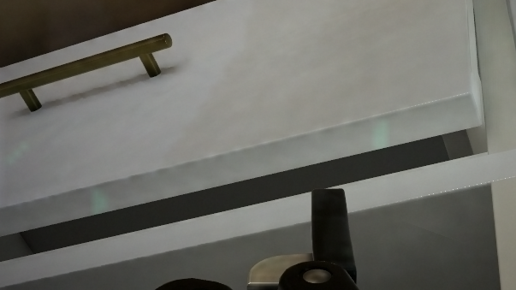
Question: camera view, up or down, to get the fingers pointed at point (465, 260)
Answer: Down.

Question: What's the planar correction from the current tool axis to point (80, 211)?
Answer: Left 14.8 centimetres / down 8.6 centimetres.

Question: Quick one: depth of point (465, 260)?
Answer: Roughly 31.7 centimetres.

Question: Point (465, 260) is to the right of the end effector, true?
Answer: Yes.

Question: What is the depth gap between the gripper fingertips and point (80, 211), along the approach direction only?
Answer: Roughly 20.0 centimetres.

